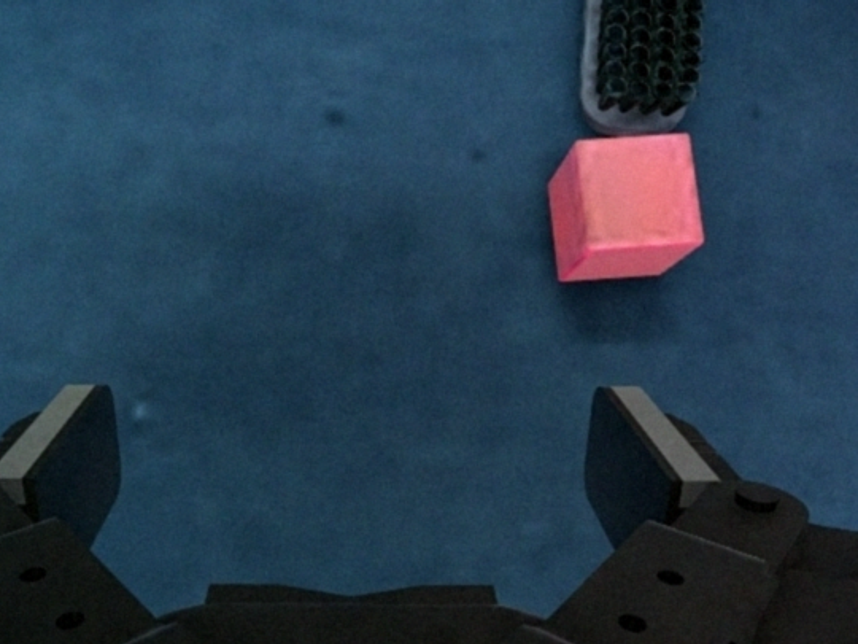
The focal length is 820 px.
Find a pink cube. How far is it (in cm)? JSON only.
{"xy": [622, 223], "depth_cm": 24.9}
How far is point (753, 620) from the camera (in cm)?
8.6
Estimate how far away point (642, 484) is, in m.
0.120
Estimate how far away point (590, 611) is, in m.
0.074
